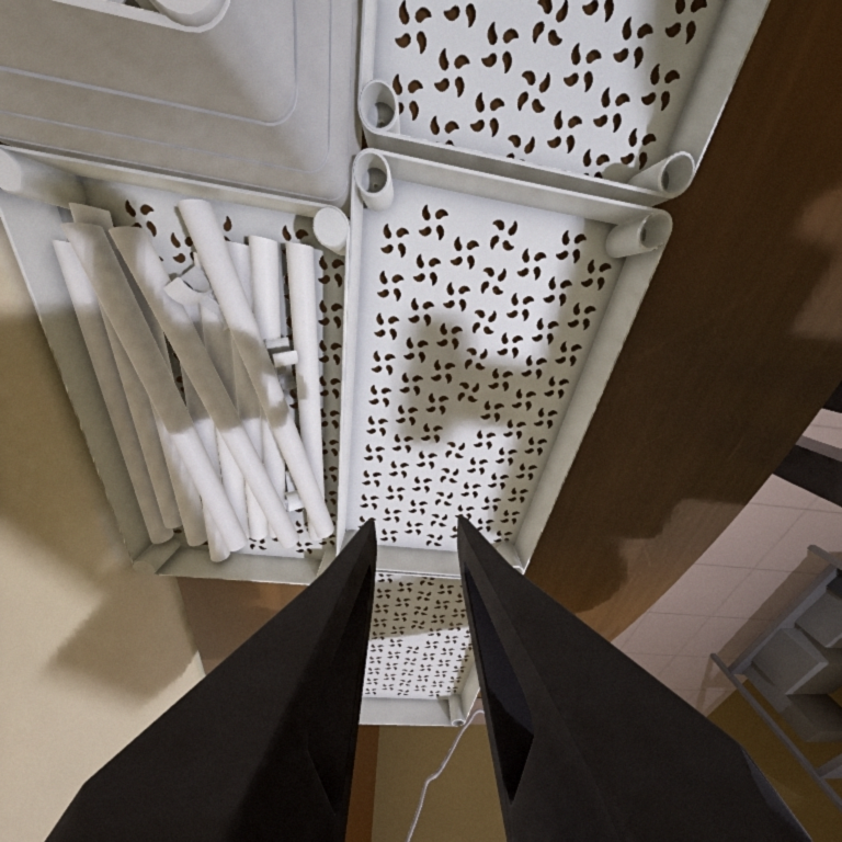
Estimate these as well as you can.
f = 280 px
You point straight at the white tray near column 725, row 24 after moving 17.8 centimetres right and 22.3 centimetres up.
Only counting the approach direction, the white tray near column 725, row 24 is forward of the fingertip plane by 14.6 centimetres.
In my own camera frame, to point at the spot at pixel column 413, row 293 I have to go up.
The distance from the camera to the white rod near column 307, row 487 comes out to 23.9 centimetres.
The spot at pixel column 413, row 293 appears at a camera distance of 21.0 centimetres.
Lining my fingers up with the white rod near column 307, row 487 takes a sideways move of 9.3 centimetres left.
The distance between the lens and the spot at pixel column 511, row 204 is 18.9 centimetres.
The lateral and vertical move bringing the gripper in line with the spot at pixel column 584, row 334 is 14.2 centimetres right and 5.5 centimetres up.
